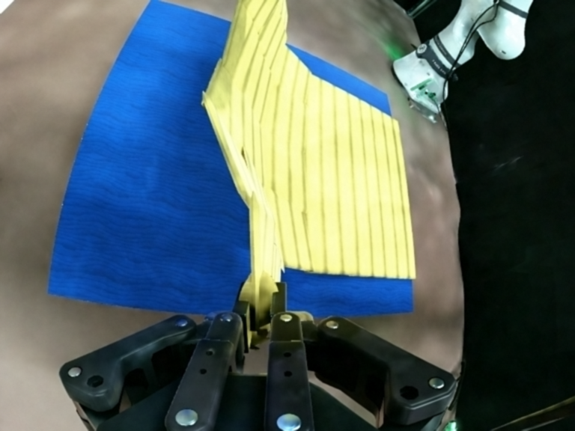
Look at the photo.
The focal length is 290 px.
Q: how far is the spot at pixel (93, 37) from the striped yellow cloth near (302, 185) in real life
Round it.
A: 17 inches
Q: Depth check: which is nearer the camera, the striped yellow cloth near (302, 185) or the spot at pixel (198, 179)?
A: The spot at pixel (198, 179)
Q: How far is the spot at pixel (546, 374) beyond the spot at pixel (93, 221) as seen from the camera? Round it.
A: 6 inches
Q: What distance is there between the spot at pixel (198, 179) and the spot at pixel (352, 274)? Round it.
A: 8 inches
Q: how far away is the spot at pixel (252, 239) from the spot at pixel (93, 221)
Round it.
A: 7 inches
Q: Who's farther from the camera here, the spot at pixel (93, 37) or the spot at pixel (252, 239)?
A: The spot at pixel (93, 37)
Q: How far is the spot at pixel (500, 141) from me, looking through this camera? Round it.
A: 26 inches
Q: What's the depth to the spot at pixel (352, 274)? Round it.
A: 14 inches
